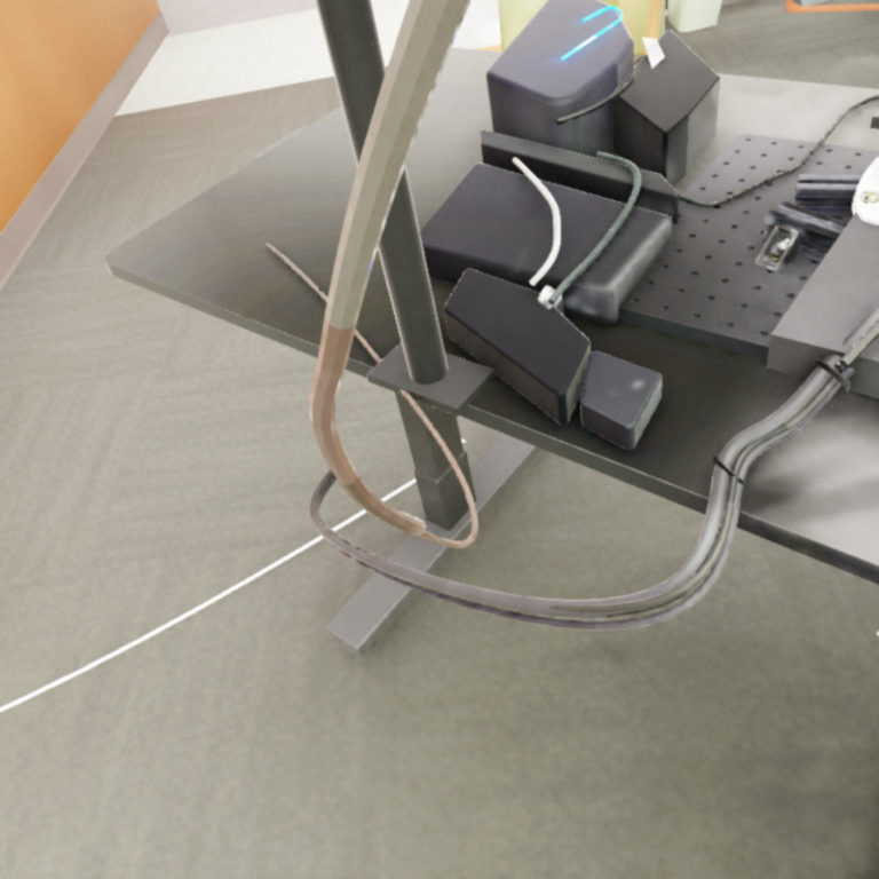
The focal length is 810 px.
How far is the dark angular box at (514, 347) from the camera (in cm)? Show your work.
True size ≈ 6.4 cm
Edge pixels: (495, 373), (546, 308)
Apparent size = √((546 - 495)² + (373 - 308)²) = 83 px
Depth = focal length × true size / apparent size = 810 × 6.4 / 83 = 62.5 cm
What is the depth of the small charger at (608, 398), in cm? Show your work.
True size ≈ 5.0 cm
Edge pixels: (582, 389), (652, 414)
Apparent size = √((652 - 582)² + (414 - 389)²) = 74 px
Depth = focal length × true size / apparent size = 810 × 5.0 / 74 = 54.7 cm
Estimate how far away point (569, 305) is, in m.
0.65
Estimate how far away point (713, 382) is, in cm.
57.5
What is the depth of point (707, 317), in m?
0.61
